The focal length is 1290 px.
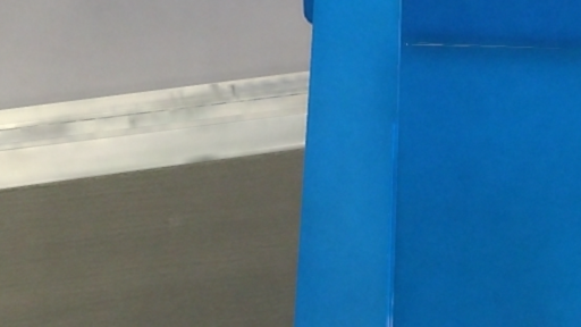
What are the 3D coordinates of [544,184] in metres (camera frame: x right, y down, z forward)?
(0.054, 0.004, 0.274)

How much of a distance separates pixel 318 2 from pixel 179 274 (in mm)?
238

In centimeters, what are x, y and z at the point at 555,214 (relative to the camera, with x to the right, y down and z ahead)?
(5.6, 1.1, 27.0)

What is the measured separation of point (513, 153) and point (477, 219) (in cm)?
1.8

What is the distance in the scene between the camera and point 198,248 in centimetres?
39.6

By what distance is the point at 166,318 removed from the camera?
1.265ft

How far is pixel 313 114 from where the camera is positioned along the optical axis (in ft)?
0.510

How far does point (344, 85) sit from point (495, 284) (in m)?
0.117

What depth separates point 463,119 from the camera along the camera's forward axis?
282mm

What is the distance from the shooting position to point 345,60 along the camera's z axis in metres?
0.159

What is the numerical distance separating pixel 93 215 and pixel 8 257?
28 millimetres

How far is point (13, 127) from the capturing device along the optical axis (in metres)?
0.452

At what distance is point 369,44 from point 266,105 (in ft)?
0.994

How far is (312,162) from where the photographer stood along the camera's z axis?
0.499 ft

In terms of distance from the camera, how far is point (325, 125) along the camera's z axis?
0.155 metres

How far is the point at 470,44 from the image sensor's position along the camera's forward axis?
0.954ft

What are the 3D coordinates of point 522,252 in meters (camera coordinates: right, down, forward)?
(0.048, 0.019, 0.266)

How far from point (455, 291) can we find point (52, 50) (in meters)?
0.210
